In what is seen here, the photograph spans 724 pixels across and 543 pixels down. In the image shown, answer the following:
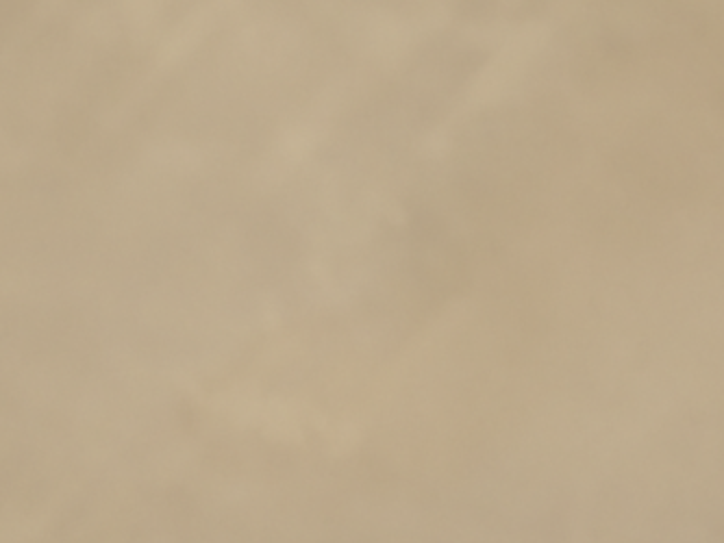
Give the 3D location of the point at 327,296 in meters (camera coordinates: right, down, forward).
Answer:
(-0.003, 0.002, 0.497)

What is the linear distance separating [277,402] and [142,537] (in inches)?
0.88

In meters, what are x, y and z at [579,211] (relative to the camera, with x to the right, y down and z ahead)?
(0.020, -0.005, 0.479)

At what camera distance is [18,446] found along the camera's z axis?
519 millimetres

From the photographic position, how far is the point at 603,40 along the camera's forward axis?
0.472 metres

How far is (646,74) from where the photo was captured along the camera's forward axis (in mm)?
471

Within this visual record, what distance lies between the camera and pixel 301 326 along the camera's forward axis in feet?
1.639

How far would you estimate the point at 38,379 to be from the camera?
1.690 ft

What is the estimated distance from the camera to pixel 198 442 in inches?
20.02

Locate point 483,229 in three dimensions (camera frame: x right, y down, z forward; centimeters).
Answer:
(1.1, -0.4, 48.6)

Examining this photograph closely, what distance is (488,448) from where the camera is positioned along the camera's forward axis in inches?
19.37

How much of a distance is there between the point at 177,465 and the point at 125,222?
0.025 metres

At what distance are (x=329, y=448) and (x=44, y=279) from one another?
33mm

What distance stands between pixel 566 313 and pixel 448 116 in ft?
0.069

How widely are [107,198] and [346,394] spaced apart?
0.098ft

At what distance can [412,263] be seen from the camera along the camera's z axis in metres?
0.491

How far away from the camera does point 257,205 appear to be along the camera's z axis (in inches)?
19.56
